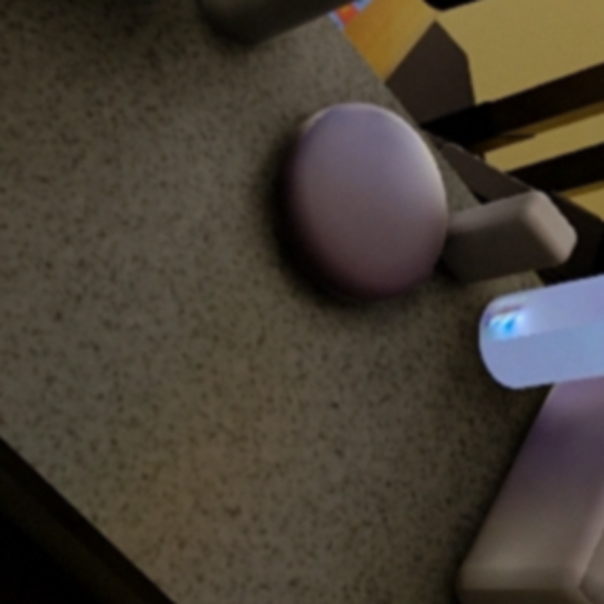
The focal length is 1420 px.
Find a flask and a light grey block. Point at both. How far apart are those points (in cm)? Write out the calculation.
Flask: pixel (596, 332), depth ≈ 118.7 cm
Light grey block: pixel (491, 237), depth ≈ 121.6 cm
Offset across the image ≈ 11.8 cm
Depth offset = 121.6 - 118.7 = 2.9 cm
Distance = √(offset across the image² + depth offset²) = √(11.8² + 2.9²) = 12.2 cm
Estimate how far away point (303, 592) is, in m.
1.10
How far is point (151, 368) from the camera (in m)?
1.04
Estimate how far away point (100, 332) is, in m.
1.02
